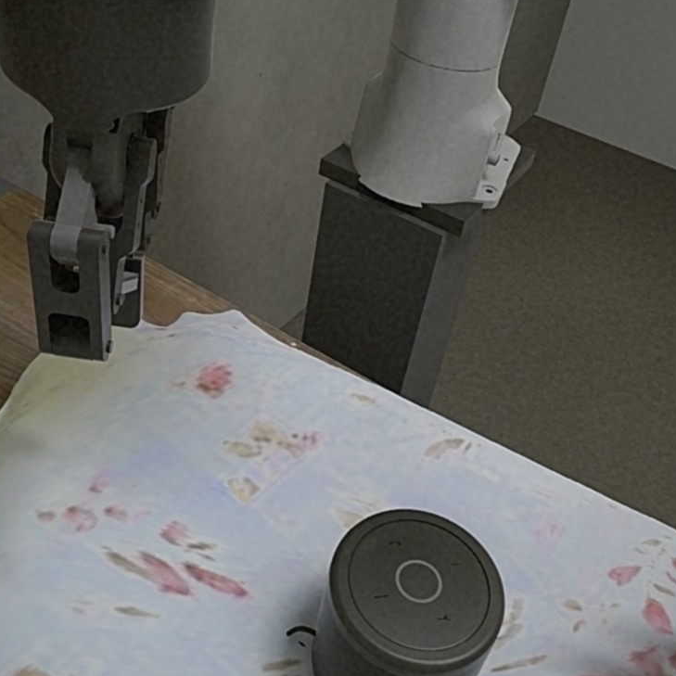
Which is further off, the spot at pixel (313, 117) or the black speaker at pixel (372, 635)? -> spot at pixel (313, 117)
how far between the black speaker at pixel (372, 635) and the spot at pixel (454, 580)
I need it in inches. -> 1.9
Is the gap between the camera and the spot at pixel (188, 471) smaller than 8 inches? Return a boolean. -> false
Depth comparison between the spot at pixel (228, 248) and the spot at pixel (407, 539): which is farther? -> spot at pixel (228, 248)
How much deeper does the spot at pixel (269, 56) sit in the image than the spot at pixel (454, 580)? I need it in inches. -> 41.0
